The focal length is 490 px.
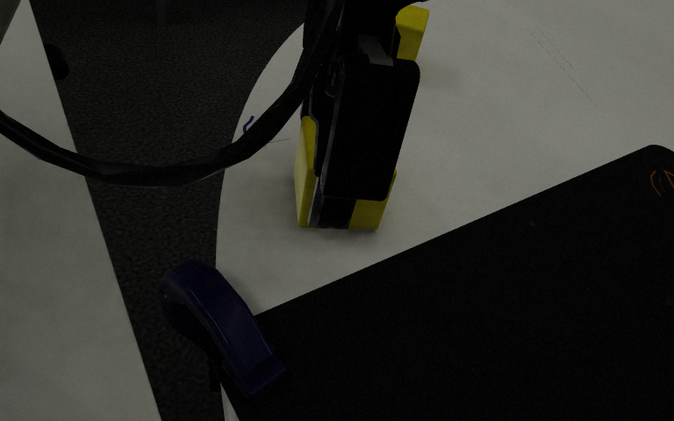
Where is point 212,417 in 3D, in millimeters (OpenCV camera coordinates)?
(-242, 404, 955)

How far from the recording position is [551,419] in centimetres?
23.5

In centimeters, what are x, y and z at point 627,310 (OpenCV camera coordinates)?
(17.3, 5.9, 29.2)

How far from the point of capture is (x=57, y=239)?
10.25 inches

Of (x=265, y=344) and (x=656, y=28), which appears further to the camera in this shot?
(x=656, y=28)

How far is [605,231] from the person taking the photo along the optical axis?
34.0 cm

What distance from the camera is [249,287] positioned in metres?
0.261

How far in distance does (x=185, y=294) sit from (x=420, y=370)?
0.119 meters

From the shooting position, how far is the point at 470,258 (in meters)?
0.300

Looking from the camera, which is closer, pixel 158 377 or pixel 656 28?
pixel 656 28

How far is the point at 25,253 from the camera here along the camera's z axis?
9.90 inches

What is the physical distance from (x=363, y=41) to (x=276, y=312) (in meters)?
0.138

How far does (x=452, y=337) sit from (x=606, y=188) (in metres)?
0.206

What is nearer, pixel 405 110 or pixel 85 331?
pixel 405 110

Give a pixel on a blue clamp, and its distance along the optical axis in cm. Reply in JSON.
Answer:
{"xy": [243, 344], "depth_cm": 21.7}

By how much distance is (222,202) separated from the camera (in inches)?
11.85

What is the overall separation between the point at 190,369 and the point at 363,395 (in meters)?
0.882

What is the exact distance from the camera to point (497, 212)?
334 mm
